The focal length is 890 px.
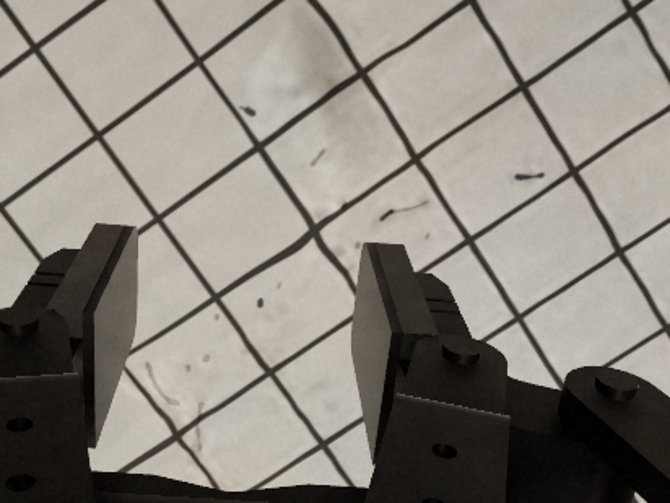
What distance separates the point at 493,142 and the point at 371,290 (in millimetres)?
216

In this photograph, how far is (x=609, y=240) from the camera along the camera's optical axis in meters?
0.357

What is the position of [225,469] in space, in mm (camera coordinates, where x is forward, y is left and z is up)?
(363, 46, -91)

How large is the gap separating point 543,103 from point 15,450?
296 millimetres

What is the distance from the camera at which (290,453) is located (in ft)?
1.195

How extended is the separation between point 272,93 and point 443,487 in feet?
0.878

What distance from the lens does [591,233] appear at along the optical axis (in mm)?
356

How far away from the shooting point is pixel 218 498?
0.086 metres

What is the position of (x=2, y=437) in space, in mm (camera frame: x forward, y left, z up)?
(80, 31, -17)

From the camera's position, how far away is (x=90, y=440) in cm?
12.5

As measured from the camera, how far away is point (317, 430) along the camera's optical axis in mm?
363

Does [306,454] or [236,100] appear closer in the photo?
[236,100]

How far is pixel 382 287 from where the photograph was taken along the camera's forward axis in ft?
0.444

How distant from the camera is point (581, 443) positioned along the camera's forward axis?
0.108 metres

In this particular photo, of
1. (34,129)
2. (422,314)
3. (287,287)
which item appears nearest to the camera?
(422,314)

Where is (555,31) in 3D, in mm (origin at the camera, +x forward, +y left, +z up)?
(338, -81, 81)

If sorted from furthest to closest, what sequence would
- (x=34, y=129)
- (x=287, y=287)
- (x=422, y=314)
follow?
1. (x=287, y=287)
2. (x=34, y=129)
3. (x=422, y=314)

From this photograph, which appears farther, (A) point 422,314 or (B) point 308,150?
(B) point 308,150

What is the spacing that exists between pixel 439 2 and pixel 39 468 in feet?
0.938

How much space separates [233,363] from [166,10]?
0.138 metres

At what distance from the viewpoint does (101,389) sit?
0.418 feet

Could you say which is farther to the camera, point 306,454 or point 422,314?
point 306,454

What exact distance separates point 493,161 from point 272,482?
158 millimetres
